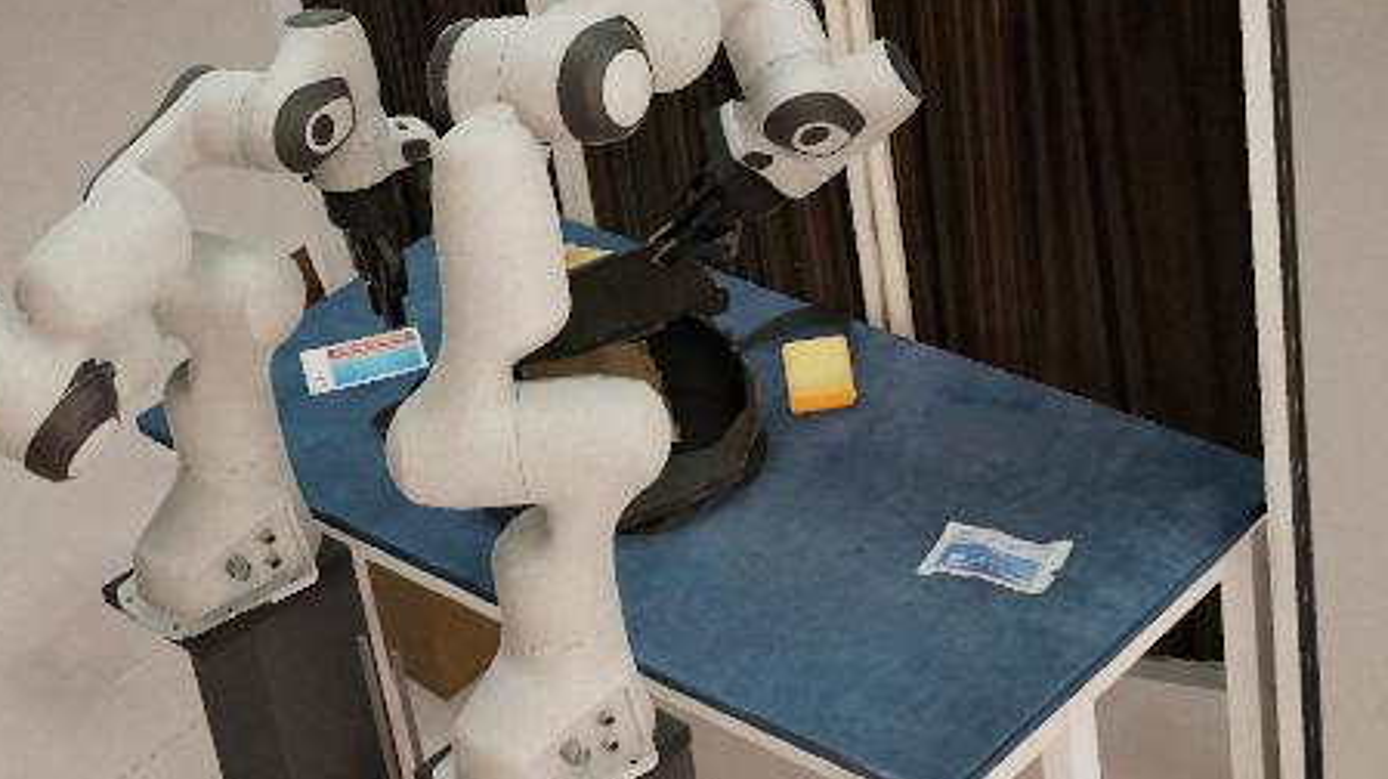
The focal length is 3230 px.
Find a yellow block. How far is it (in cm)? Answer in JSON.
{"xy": [814, 384], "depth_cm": 349.5}
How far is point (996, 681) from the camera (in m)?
3.06
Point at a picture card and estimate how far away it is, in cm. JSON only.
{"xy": [319, 366], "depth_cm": 372.8}
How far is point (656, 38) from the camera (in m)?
2.91
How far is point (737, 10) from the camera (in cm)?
315.0
